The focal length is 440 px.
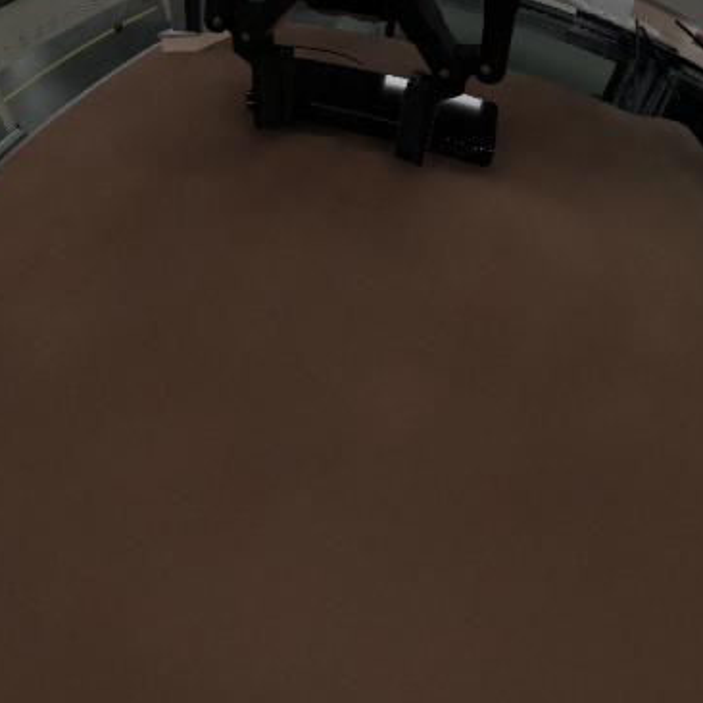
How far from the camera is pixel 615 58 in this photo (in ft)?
2.312

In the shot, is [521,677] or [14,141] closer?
[521,677]

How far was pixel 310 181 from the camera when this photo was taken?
0.207 m

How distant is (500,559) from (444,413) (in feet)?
0.178

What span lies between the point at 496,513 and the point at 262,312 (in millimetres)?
111

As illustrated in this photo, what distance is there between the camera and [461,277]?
183 millimetres

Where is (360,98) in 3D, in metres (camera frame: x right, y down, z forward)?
(0.003, -0.152, 0.235)

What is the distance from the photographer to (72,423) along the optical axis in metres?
0.133

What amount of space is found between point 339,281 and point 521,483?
104mm

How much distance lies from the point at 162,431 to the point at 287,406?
4.4cm

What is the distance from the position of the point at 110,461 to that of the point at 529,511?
13.9cm

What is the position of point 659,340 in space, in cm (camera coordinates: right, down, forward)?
(14.7, 0.0, 17.5)

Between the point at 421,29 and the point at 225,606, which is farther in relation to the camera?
the point at 421,29

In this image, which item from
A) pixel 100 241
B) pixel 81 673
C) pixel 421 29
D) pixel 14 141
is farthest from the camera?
pixel 14 141

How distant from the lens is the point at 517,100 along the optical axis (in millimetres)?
288

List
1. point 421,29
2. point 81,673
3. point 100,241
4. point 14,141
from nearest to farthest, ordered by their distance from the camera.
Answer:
point 81,673, point 421,29, point 100,241, point 14,141

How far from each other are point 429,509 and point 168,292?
0.126m

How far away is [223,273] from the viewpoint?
0.566 feet

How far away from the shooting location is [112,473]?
0.418ft

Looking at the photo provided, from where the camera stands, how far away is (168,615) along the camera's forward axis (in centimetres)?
10.8

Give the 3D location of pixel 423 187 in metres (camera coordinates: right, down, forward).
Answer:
(0.037, -0.085, 0.213)

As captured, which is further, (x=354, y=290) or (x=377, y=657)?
(x=354, y=290)

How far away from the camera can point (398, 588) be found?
0.119 metres
